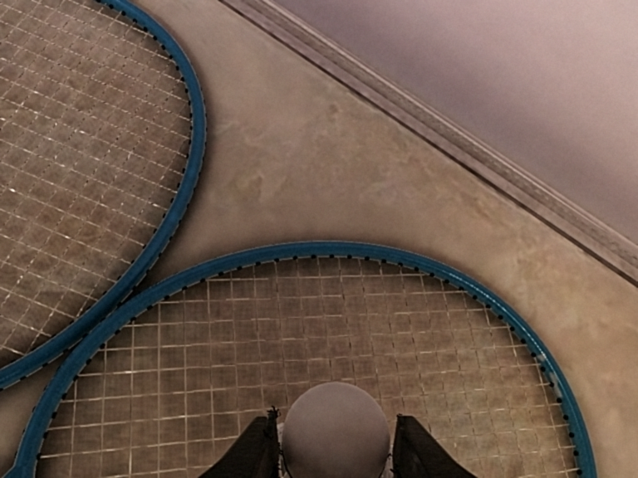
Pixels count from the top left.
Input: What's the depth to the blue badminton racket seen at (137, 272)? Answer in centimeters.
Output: 24.0 centimeters.
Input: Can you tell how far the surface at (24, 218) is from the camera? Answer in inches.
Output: 9.6 inches.
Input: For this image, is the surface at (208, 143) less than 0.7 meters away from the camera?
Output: Yes.
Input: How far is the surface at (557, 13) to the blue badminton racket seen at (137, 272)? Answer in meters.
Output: 0.240 meters.
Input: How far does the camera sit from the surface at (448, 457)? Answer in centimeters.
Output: 11.3 centimeters.
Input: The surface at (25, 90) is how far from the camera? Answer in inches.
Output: 11.0 inches.
